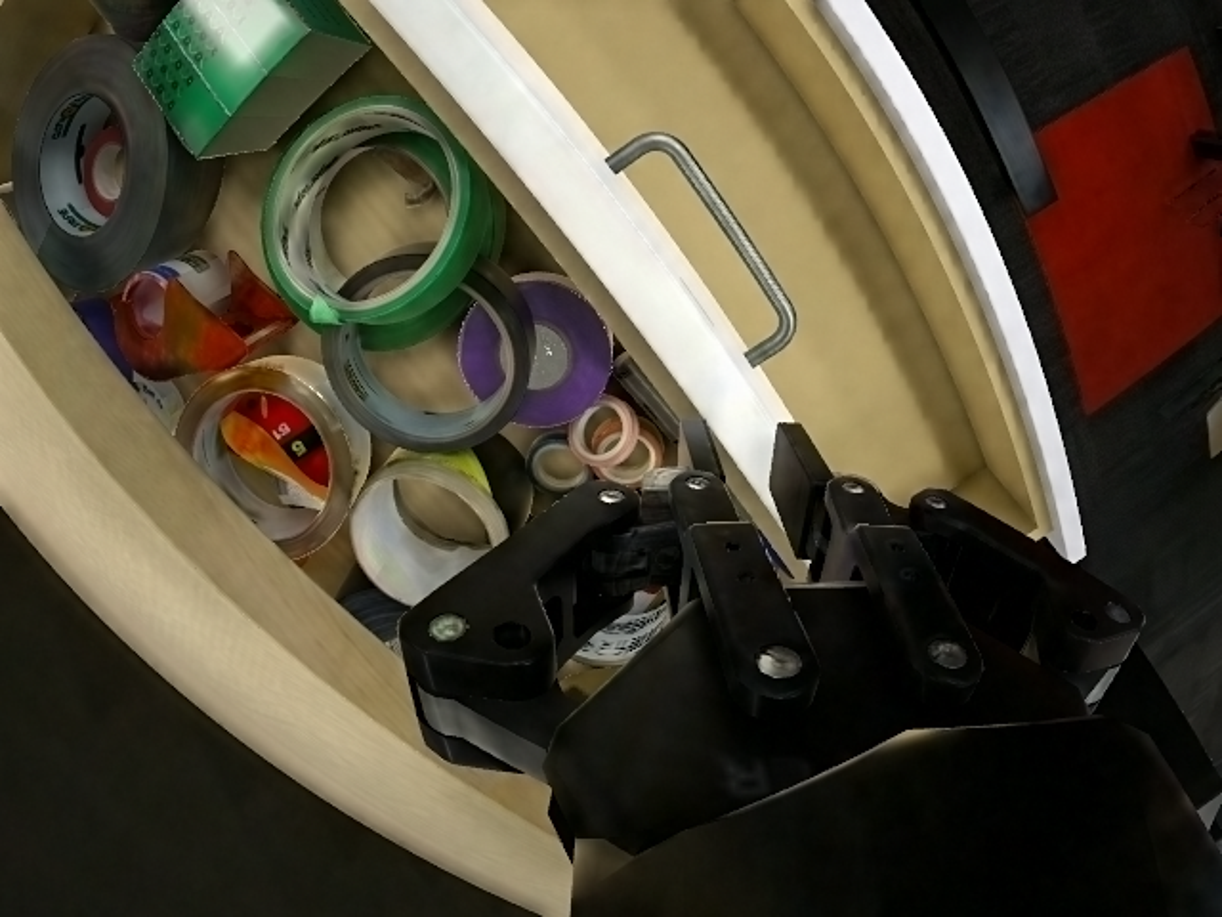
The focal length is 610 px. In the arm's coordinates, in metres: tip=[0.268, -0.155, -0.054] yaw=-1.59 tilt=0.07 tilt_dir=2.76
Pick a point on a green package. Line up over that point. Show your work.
Green package: pixel (254, 79)
Spot straight below the gripper: (726, 411)
Offset right in the picture ~ -0.183 m
Offset up in the picture ~ 0.122 m
Picture right, in the arm's axes = (cos(yaw), sin(yaw)) = (cos(-1.59), sin(-1.59)) = (-0.019, -1.000)
Picture up, in the arm's axes = (-sin(yaw), cos(yaw)) = (1.000, -0.019)
Move = offset right * picture right + offset up * picture up = -0.183 * (-0.019, -1.000) + 0.122 * (1.000, -0.019) = (0.125, 0.181) m
New position = tip + move = (0.268, -0.155) + (0.125, 0.181) = (0.393, 0.026) m
Distance to move = sqrt(0.125**2 + 0.181**2) = 0.220 m
Already lined up (within 0.02 m)? 0.220 >= 0.02, so no
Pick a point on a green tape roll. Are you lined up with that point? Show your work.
Green tape roll: pixel (426, 291)
Spot straight below the gripper: (726, 411)
Offset right in the picture ~ -0.108 m
Offset up in the picture ~ 0.031 m
Picture right, in the arm's axes = (cos(yaw), sin(yaw)) = (cos(-1.59), sin(-1.59)) = (-0.019, -1.000)
Picture up, in the arm's axes = (-sin(yaw), cos(yaw)) = (1.000, -0.019)
Move = offset right * picture right + offset up * picture up = -0.108 * (-0.019, -1.000) + 0.031 * (1.000, -0.019) = (0.033, 0.107) m
New position = tip + move = (0.268, -0.155) + (0.033, 0.107) = (0.301, -0.048) m
Distance to move = sqrt(0.033**2 + 0.107**2) = 0.112 m
Lined up (within 0.02 m)? 0.112 >= 0.02, so no
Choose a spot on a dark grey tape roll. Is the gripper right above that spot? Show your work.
Dark grey tape roll: pixel (499, 409)
Spot straight below the gripper: (726, 411)
Offset right in the picture ~ -0.089 m
Offset up in the picture ~ -0.030 m
Picture right, in the arm's axes = (cos(yaw), sin(yaw)) = (cos(-1.59), sin(-1.59)) = (-0.019, -1.000)
Picture up, in the arm's axes = (-sin(yaw), cos(yaw)) = (1.000, -0.019)
Move = offset right * picture right + offset up * picture up = -0.089 * (-0.019, -1.000) + (-0.030) * (1.000, -0.019) = (-0.028, 0.090) m
New position = tip + move = (0.268, -0.155) + (-0.028, 0.090) = (0.240, -0.065) m
Distance to move = sqrt((-0.028)**2 + 0.090**2) = 0.094 m
Lined up (within 0.02 m)? 0.094 >= 0.02, so no
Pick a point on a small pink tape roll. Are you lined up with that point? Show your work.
Small pink tape roll: pixel (579, 447)
Spot straight below the gripper: (726, 411)
Offset right in the picture ~ -0.057 m
Offset up in the picture ~ -0.062 m
Picture right, in the arm's axes = (cos(yaw), sin(yaw)) = (cos(-1.59), sin(-1.59)) = (-0.019, -1.000)
Picture up, in the arm's axes = (-sin(yaw), cos(yaw)) = (1.000, -0.019)
Move = offset right * picture right + offset up * picture up = -0.057 * (-0.019, -1.000) + (-0.062) * (1.000, -0.019) = (-0.061, 0.058) m
New position = tip + move = (0.268, -0.155) + (-0.061, 0.058) = (0.207, -0.097) m
Distance to move = sqrt((-0.061)**2 + 0.058**2) = 0.084 m
Lined up (within 0.02 m)? 0.084 >= 0.02, so no
